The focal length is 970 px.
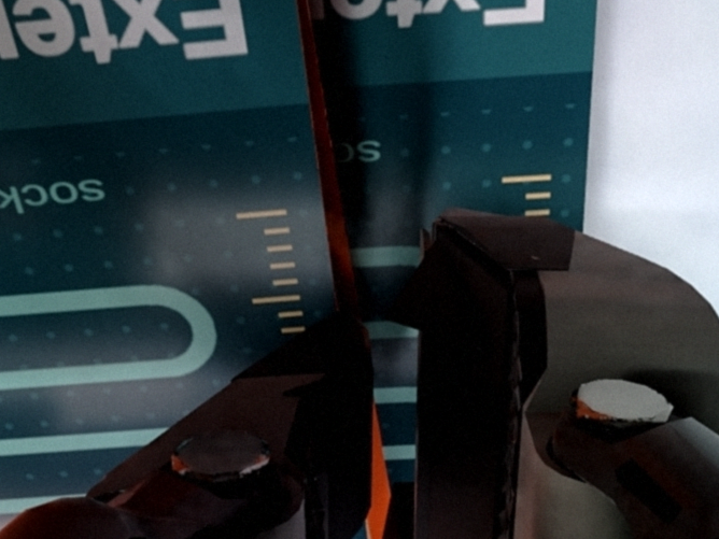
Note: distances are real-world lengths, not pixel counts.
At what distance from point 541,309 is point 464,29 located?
40 millimetres

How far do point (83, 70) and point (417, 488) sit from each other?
6.1 centimetres

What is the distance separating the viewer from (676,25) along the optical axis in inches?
4.47

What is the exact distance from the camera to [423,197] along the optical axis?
0.12 metres

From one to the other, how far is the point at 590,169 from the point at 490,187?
0.045ft

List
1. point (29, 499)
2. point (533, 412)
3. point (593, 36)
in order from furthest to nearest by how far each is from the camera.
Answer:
point (29, 499), point (593, 36), point (533, 412)

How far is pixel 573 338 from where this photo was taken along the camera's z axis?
85mm

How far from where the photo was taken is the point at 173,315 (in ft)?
0.41

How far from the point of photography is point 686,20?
11.3cm

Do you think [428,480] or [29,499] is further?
[29,499]

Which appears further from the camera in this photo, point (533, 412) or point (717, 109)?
point (717, 109)

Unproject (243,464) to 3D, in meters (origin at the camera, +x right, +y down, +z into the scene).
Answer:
(-0.009, 0.015, 0.076)

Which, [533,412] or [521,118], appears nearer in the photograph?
[533,412]

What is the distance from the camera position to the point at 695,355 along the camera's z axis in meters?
0.09

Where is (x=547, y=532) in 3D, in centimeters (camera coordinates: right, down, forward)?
(1.5, 2.1, 7.8)

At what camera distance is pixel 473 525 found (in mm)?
102

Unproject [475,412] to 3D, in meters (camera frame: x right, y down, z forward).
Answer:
(0.012, 0.015, 0.098)

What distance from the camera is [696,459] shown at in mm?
67

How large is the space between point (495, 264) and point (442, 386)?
0.058 ft

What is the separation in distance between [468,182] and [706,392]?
1.79 inches

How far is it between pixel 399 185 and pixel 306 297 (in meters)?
0.02

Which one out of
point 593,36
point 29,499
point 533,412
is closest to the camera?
point 533,412

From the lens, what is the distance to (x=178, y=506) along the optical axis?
0.230 feet
